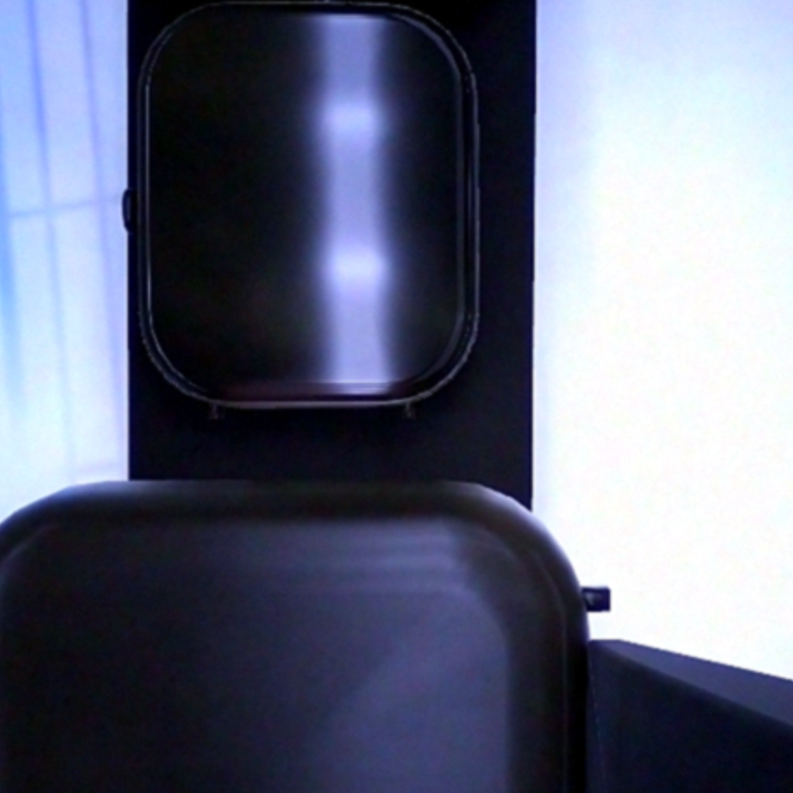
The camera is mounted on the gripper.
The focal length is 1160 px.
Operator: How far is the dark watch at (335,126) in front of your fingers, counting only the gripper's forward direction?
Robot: Around 6.3 centimeters
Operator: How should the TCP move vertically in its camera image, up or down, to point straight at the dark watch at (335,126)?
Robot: Up
